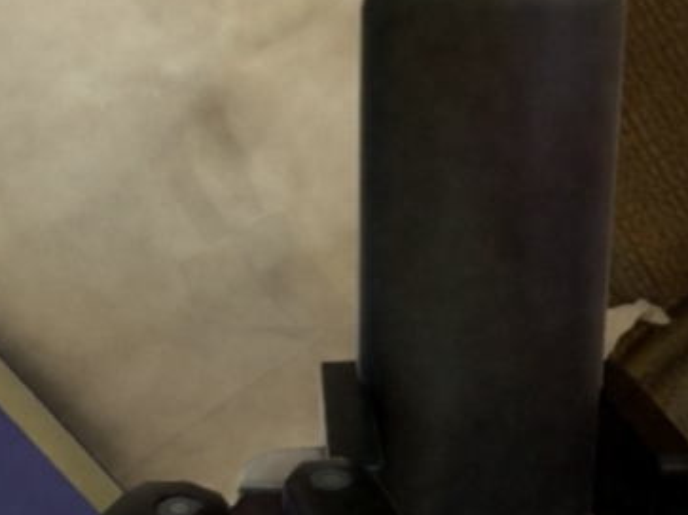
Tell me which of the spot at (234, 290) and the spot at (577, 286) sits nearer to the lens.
spot at (577, 286)
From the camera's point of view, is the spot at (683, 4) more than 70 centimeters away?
No
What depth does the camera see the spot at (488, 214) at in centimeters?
14.5
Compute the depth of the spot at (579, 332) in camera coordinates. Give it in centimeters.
15.0
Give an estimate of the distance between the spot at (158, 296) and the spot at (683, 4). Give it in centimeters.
24.9
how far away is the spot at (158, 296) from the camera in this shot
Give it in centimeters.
24.9
